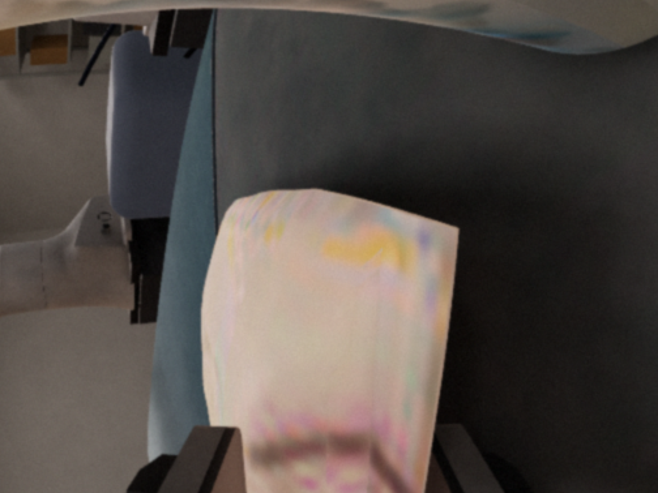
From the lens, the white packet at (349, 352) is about 6.4 centimeters away.
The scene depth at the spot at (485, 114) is 8.2 centimeters.
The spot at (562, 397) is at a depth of 6.9 centimeters.
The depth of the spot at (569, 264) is 6.8 centimeters.
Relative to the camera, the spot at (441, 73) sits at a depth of 9.1 centimeters.
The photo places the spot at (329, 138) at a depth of 13.3 centimeters.
